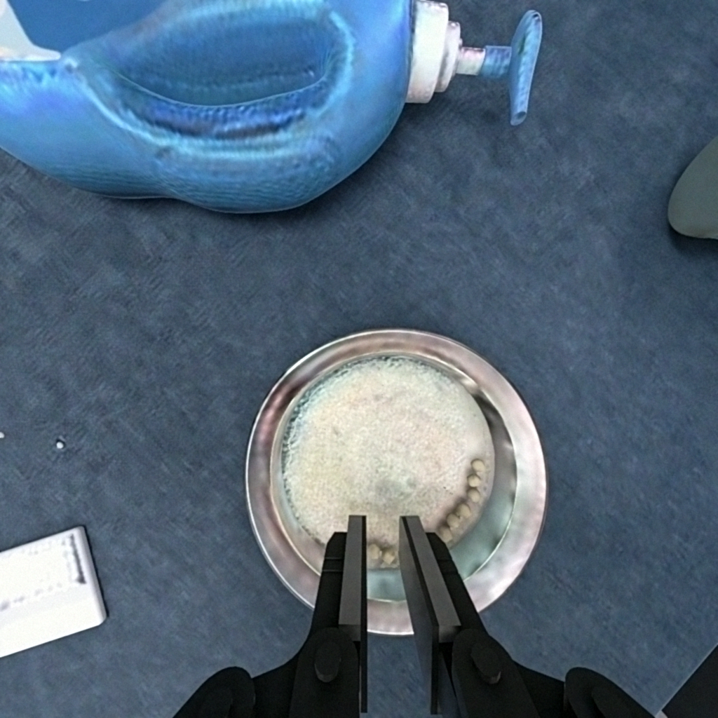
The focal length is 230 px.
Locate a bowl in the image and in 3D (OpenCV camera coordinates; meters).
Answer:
(522, 484), at (0.075, 0.057, 0.106)

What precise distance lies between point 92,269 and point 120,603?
0.697 ft

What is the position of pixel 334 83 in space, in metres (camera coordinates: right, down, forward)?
(-0.011, -0.120, 0.101)

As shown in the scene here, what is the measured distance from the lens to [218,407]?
0.486 feet

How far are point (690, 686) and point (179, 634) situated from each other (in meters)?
0.429

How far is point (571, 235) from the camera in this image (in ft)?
0.499

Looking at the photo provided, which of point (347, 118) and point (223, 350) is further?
point (223, 350)

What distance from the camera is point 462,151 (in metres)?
0.155

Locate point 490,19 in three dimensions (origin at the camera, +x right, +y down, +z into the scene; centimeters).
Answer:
(9.0, -23.3, 15.9)

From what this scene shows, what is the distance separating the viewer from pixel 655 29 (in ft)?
0.518

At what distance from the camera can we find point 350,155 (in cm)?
11.9

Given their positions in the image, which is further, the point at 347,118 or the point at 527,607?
the point at 527,607

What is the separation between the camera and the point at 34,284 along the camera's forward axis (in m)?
0.152

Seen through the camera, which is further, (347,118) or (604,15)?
(604,15)

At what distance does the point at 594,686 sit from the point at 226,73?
0.244 meters

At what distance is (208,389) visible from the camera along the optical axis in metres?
0.149

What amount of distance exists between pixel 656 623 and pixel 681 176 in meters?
0.279

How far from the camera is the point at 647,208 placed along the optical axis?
153 mm
